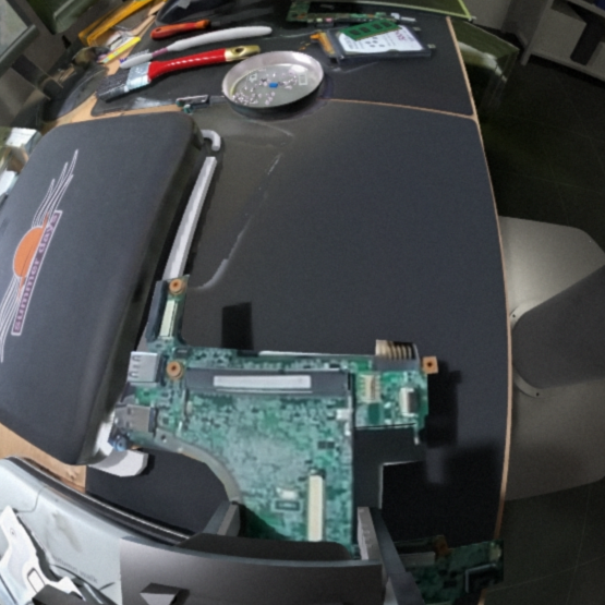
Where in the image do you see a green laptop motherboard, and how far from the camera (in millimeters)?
[311, 468], 119 millimeters

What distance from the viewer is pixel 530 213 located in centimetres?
102.5

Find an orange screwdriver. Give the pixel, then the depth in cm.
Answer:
[162,32], 30.8 cm

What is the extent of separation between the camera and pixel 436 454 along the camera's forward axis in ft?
0.571

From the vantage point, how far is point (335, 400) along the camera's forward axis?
12.9cm

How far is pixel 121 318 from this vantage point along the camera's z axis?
17.8cm

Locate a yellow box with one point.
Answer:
(126,14)

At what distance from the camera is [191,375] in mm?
139

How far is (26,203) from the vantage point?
0.214 metres

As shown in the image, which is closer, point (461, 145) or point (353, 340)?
point (353, 340)

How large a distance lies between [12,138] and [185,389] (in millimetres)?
342

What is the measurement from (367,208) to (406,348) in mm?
123

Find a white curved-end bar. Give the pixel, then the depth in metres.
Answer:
[176,265], 0.212 metres

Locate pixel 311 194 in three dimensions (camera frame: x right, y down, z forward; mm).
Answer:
(6, -76, 231)

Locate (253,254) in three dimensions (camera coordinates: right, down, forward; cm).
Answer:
(-3.2, -3.1, 22.0)

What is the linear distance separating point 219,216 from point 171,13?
1.205 ft

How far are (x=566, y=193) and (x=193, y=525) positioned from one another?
1544 mm

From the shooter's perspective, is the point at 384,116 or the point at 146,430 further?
the point at 384,116

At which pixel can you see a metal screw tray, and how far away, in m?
(285, 106), 0.240 m

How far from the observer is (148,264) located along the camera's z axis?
19.5 cm

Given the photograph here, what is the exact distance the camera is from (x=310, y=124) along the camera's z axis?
0.826 feet
